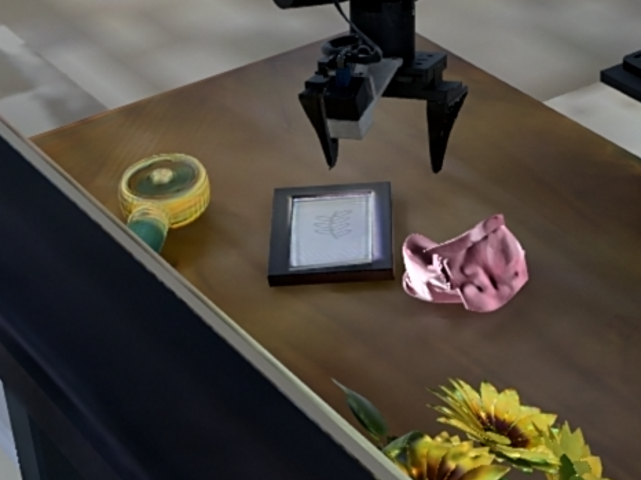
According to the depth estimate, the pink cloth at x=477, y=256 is one hundred sixty-two centimetres from the camera.
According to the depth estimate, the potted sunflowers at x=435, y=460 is one hundred twenty centimetres from the camera.
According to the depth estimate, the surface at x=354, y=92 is one hundred sixty centimetres from the camera.
